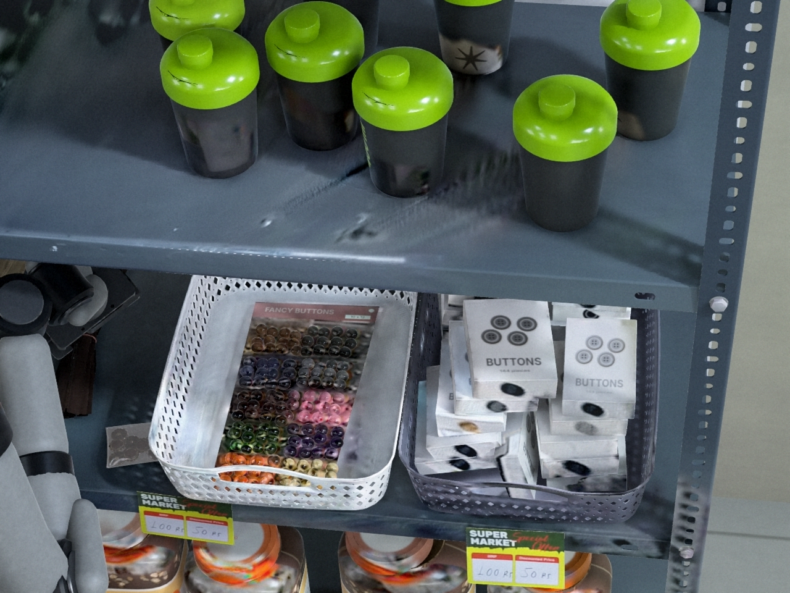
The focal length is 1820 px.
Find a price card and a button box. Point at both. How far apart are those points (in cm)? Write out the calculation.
Price card: pixel (178, 509), depth ≈ 193.5 cm
Button box: pixel (503, 369), depth ≈ 181.8 cm
Offset in the image plane ≈ 37.0 cm
Depth offset = 193.5 - 181.8 = 11.7 cm
Straight-line distance = sqrt(offset in the image plane^2 + depth offset^2) = sqrt(37.0^2 + 11.7^2) = 38.8 cm
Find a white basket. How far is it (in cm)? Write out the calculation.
Pixel: (230, 319)
Edge pixels: (160, 385), (402, 403)
Apparent span = sqrt((402 - 160)^2 + (403 - 385)^2) = 243 px
Real span ≈ 26.4 cm
Depth = focal length * real span / apparent span = 1820 * 26.4 / 243 = 197.7 cm
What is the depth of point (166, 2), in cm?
167.7
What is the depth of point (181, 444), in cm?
196.7
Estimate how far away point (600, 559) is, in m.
2.070
